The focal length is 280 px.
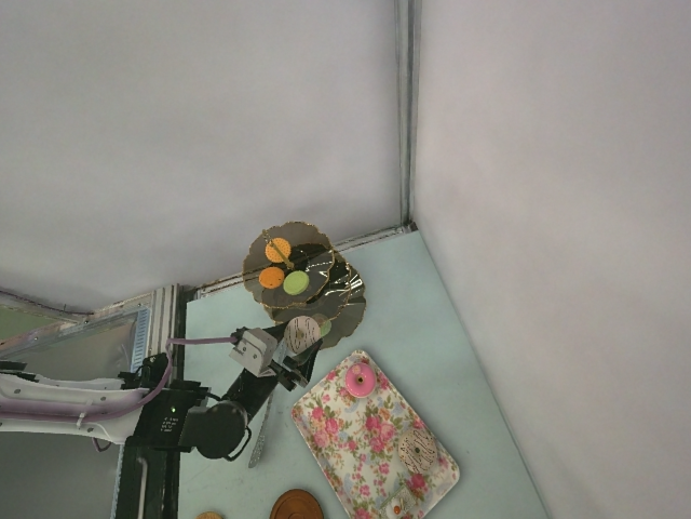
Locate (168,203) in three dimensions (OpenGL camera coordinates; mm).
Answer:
(-375, 118, -577)

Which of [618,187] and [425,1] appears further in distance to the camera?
[425,1]

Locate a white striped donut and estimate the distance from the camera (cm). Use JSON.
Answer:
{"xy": [308, 327], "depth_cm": 50.1}

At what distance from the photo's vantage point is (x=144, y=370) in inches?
28.45

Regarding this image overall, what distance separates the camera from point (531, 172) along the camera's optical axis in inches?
10.32

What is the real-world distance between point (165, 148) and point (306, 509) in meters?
0.723

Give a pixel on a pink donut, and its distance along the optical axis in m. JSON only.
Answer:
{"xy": [352, 373], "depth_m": 0.610}

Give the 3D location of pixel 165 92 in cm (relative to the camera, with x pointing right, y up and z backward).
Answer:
(-26.6, 24.6, -40.1)

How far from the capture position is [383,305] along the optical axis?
0.695m

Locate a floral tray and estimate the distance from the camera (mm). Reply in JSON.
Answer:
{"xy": [341, 441], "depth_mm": 580}

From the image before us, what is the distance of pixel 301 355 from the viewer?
0.442 m

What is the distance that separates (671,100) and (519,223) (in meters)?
0.168

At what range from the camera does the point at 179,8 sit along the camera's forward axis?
330 mm

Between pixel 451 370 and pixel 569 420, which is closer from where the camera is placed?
pixel 569 420

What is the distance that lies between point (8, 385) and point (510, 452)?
0.766 m

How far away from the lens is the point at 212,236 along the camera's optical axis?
69.8 centimetres

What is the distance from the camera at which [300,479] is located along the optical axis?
1.862 feet

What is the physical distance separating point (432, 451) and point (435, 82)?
2.057ft

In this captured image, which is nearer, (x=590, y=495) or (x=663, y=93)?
(x=663, y=93)

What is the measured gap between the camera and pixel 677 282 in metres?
0.169
